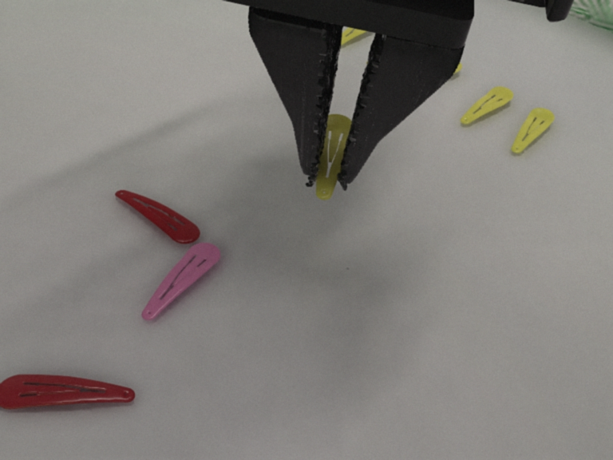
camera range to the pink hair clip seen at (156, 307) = 10.5 inches
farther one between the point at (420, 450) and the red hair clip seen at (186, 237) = the red hair clip seen at (186, 237)
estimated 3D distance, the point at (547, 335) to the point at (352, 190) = 4.2 inches
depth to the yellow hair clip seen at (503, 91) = 15.9 inches
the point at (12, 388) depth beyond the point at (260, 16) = 2.0 inches
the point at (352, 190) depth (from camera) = 13.2 inches
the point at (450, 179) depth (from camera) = 13.8 inches
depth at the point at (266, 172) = 13.2 inches
